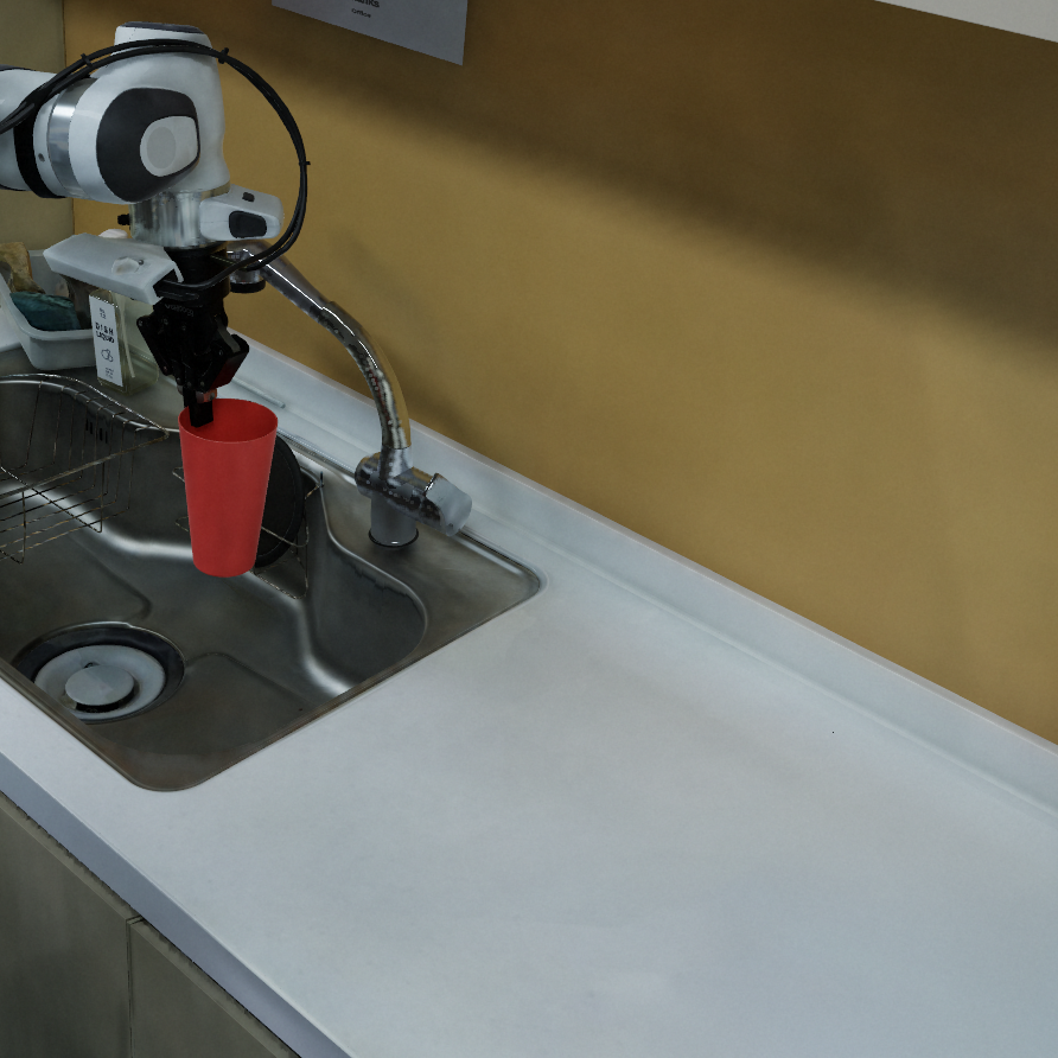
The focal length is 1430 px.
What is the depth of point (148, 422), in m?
1.76
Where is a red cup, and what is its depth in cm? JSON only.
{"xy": [228, 477], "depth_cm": 129.1}
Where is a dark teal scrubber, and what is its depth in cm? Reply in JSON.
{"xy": [57, 318], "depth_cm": 182.2}
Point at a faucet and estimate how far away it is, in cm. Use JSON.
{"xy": [402, 497], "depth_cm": 151.5}
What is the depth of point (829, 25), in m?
1.20
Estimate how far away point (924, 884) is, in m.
1.17
